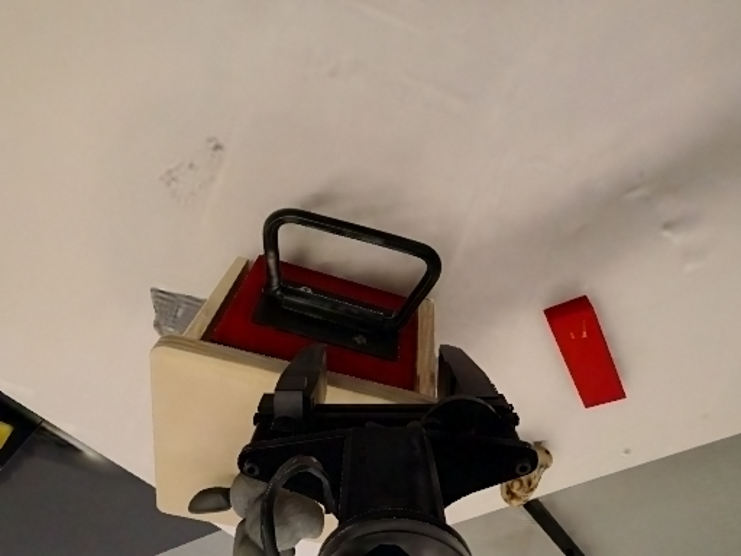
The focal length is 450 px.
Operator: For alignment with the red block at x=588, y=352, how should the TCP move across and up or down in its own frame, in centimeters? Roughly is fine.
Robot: right: 14 centimeters, down: 4 centimeters
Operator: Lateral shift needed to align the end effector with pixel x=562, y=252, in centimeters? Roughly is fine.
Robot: right: 12 centimeters
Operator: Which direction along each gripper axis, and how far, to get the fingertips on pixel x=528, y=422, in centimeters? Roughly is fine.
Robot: right: 13 centimeters, down: 12 centimeters, forward: 13 centimeters
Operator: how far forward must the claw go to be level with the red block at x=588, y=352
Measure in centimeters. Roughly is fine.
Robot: 9 centimeters
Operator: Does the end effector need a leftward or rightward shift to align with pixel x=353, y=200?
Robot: left
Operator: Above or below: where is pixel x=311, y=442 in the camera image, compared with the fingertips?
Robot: below
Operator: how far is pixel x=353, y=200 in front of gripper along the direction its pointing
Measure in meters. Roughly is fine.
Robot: 0.09 meters
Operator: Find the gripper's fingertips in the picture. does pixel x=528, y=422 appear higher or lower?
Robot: lower
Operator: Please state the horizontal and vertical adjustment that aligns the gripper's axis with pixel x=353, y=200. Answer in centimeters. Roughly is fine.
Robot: left: 2 centimeters, up: 7 centimeters
